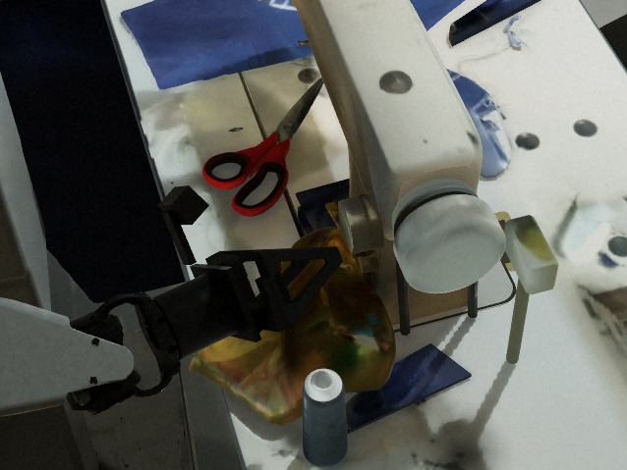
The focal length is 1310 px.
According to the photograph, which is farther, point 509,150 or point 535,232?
point 509,150

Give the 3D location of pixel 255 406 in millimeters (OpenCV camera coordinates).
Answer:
(-53, 155, 1181)

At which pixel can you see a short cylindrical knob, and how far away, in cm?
(360, 221), 114.5 cm

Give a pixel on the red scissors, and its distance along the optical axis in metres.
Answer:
(276, 154), 1.384 metres

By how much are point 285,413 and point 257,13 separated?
564 millimetres

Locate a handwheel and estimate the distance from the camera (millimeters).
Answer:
(459, 241), 1075 millimeters

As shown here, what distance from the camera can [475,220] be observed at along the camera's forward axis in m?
1.070

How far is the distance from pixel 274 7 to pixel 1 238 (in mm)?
523

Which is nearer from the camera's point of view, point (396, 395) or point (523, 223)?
point (523, 223)

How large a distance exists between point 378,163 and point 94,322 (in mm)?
276

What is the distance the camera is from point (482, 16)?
1518 millimetres

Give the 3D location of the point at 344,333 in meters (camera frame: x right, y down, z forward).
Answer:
(0.028, 0.089, 1.185)

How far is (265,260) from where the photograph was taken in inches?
41.69

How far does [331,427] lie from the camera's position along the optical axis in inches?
43.57

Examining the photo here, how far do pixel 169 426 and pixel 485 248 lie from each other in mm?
800

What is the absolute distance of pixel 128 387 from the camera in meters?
1.053

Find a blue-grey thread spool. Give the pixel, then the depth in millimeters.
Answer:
(318, 449), 1133 millimeters

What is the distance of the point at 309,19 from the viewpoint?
1.290 m

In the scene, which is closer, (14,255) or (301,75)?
(14,255)

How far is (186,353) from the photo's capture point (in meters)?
1.081

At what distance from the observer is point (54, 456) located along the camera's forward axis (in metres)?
1.514
